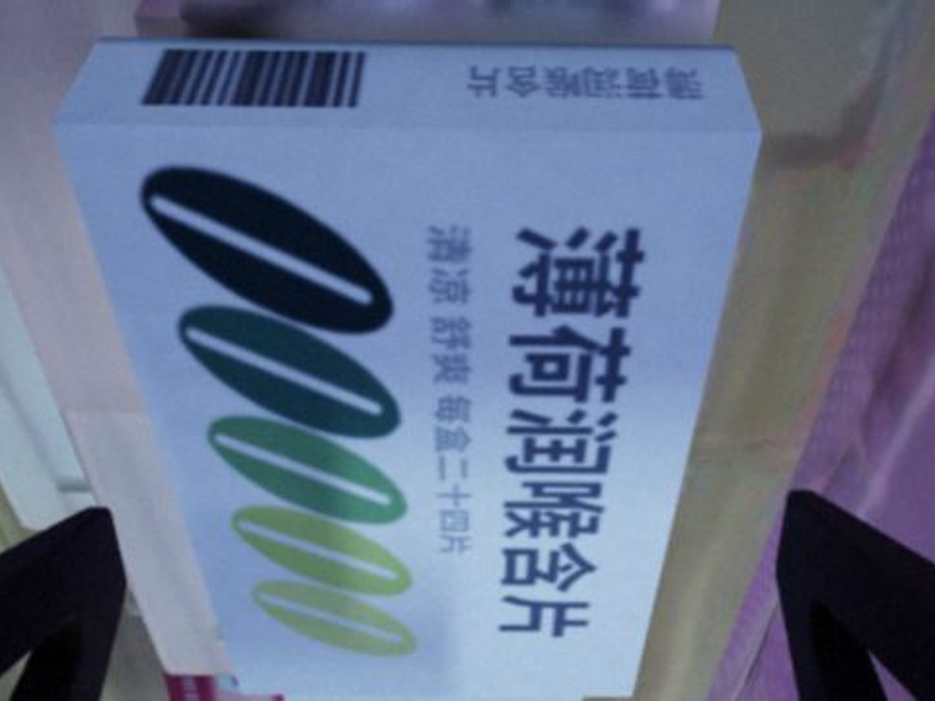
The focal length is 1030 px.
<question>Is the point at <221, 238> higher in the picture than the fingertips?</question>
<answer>Yes</answer>
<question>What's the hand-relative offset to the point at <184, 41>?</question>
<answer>Left by 1.2 in / up by 2.4 in / forward by 0.8 in</answer>
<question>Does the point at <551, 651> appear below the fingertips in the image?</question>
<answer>Yes</answer>
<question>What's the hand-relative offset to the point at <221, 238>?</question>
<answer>Left by 1.1 in / up by 1.6 in / forward by 0.3 in</answer>
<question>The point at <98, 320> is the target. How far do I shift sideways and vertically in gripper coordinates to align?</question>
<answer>Left by 3.4 in / down by 1.0 in</answer>
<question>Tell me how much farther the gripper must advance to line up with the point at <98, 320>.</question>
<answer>4.2 in</answer>
